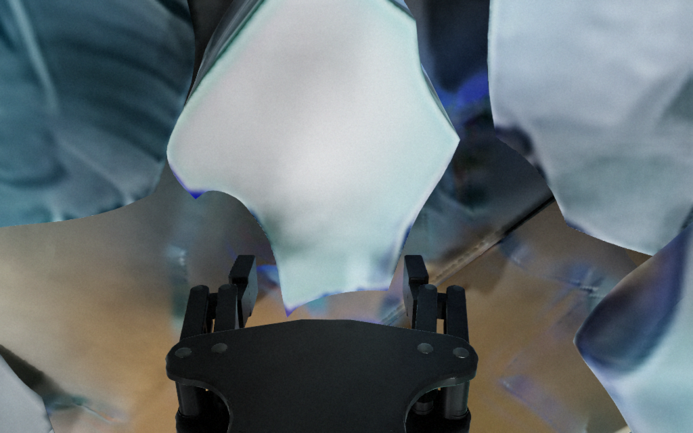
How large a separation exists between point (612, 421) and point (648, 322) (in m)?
0.100

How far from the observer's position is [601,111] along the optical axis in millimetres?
173

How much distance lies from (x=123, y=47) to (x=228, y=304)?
11.2cm

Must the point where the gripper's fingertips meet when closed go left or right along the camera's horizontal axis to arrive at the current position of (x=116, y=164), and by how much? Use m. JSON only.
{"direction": "left", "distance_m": 0.094}

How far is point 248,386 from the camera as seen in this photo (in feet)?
0.430

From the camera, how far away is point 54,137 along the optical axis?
0.633 feet

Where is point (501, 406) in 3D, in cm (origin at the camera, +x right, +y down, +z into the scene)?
(7.7, 9.4, 24.8)

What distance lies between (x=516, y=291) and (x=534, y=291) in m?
0.013

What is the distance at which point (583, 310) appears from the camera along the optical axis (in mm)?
240

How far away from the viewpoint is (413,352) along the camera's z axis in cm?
14.4

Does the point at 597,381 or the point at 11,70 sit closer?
the point at 11,70

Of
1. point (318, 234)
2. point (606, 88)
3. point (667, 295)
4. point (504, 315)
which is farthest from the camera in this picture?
point (504, 315)

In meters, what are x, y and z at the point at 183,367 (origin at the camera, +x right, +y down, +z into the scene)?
(-0.045, 0.042, 0.138)

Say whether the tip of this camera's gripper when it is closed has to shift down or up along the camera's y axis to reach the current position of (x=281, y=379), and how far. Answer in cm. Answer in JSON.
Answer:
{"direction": "down", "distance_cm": 1.9}

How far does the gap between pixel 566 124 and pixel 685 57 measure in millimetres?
40

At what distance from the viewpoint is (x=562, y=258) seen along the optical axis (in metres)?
0.269

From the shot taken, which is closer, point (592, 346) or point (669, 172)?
point (592, 346)

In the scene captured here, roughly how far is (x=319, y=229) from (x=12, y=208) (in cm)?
11.8

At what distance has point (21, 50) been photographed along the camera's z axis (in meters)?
0.175

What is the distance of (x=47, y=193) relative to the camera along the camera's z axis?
0.199 metres

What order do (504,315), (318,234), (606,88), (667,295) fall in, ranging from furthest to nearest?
(504,315) → (318,234) → (606,88) → (667,295)

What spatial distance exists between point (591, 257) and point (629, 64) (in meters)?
0.122

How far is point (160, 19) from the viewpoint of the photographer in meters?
0.207

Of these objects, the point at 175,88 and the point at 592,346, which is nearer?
the point at 592,346

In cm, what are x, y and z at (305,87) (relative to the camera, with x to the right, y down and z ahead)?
(-1.4, -4.3, 16.8)

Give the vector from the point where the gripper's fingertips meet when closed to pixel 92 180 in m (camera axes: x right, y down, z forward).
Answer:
(-0.101, -0.040, 0.000)

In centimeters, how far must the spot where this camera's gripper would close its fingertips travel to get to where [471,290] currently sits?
13.4
